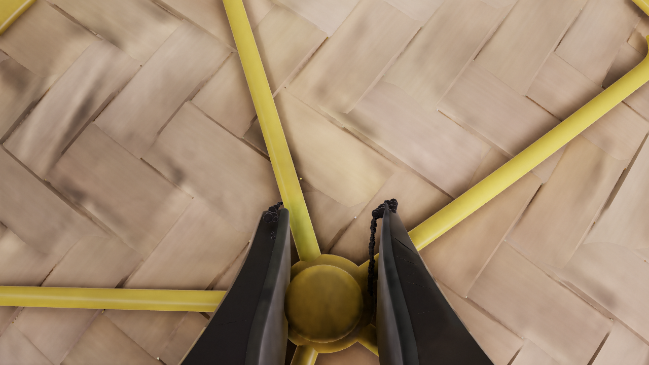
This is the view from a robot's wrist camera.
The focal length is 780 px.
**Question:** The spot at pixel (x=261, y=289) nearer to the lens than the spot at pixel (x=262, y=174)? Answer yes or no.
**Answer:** Yes

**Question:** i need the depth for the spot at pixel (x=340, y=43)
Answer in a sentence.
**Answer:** The estimated depth of the spot at pixel (x=340, y=43) from the camera is 166mm.

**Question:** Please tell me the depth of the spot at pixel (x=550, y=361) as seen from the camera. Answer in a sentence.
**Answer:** The depth of the spot at pixel (x=550, y=361) is 152mm.

